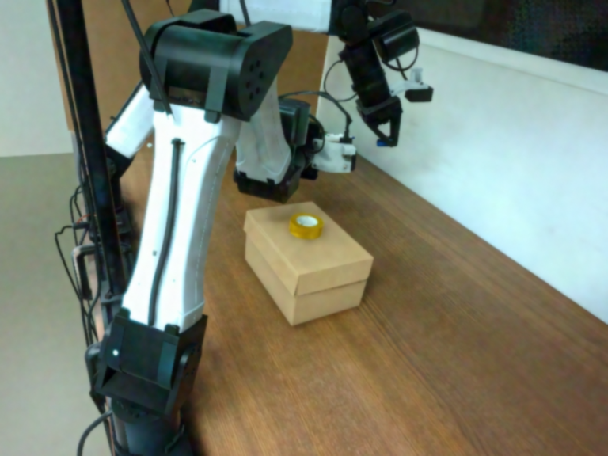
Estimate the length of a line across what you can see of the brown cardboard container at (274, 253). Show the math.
Real span: about 22.0 cm
Edge pixels: (273, 206), (344, 309)
Apparent span = sqrt((344 - 273)^2 + (309 - 206)^2) = 125 px
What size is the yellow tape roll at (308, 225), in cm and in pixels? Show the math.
Real span: about 5.5 cm
Edge pixels: (289, 223), (322, 228)
Apparent span = sqrt((322 - 289)^2 + (228 - 223)^2) = 33 px
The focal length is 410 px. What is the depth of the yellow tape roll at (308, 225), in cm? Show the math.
Distance = focal length * real span / apparent span = 410 * 5.5 / 33 = 68.3 cm
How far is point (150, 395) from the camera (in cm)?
39.1
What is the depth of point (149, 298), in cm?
36.5
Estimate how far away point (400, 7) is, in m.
1.137
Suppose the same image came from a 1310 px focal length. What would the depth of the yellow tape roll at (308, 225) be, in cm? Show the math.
Distance = focal length * real span / apparent span = 1310 * 5.5 / 33 = 218.3 cm
